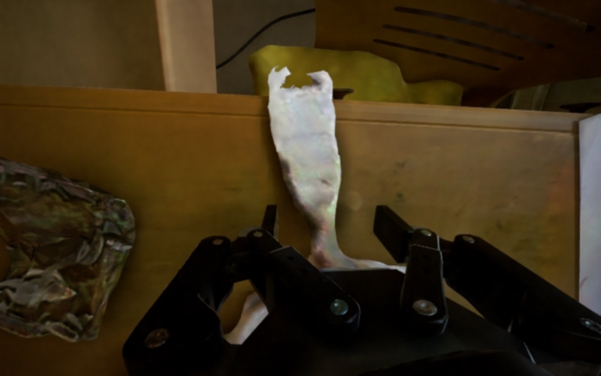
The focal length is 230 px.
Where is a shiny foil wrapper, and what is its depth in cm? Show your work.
Pixel: (97, 230)
Opposite edges: (7, 249), (131, 249)
Size in the image = 131 − 7 = 124 px
True size ≈ 9.5 cm
Distance from the camera = focal length × true size ÷ size in the image = 230 × 9.5 ÷ 124 = 17.6 cm
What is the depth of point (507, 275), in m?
0.091
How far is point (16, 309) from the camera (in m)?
0.180
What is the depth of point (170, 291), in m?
0.078
